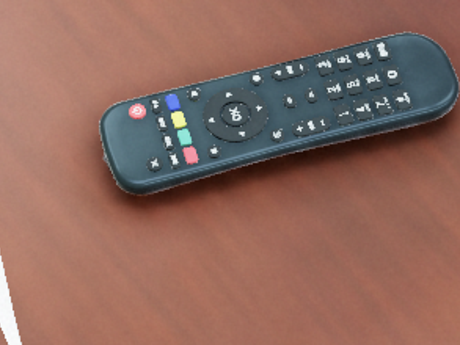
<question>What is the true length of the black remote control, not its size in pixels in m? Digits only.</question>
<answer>0.147</answer>
